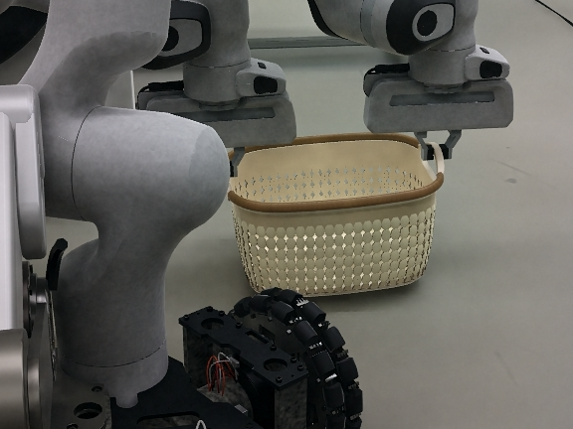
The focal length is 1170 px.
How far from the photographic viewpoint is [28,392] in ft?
2.713

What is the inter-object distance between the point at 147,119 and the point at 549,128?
4.016ft

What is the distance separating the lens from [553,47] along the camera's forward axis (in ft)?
8.374

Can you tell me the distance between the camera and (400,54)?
4.712ft

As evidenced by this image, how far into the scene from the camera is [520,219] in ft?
5.878

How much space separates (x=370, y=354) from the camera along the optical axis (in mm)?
1459

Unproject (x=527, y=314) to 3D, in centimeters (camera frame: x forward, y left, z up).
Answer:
(154.0, -32.0, -13.3)

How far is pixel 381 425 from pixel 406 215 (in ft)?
1.019

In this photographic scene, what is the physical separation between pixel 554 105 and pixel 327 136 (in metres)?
0.712

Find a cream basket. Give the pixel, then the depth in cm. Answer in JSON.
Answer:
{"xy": [279, 231], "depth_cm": 150.5}

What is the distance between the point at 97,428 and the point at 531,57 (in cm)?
165.9

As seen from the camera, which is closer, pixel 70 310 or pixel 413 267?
pixel 70 310

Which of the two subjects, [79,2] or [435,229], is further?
[435,229]

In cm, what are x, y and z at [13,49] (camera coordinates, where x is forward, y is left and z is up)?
(164.0, 38.1, 23.1)

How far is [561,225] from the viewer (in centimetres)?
177.2

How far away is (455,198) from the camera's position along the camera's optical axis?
1.864 metres

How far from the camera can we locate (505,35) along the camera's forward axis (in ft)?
8.632

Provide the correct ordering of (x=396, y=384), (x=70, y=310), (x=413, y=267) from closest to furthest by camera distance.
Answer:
(x=70, y=310), (x=396, y=384), (x=413, y=267)
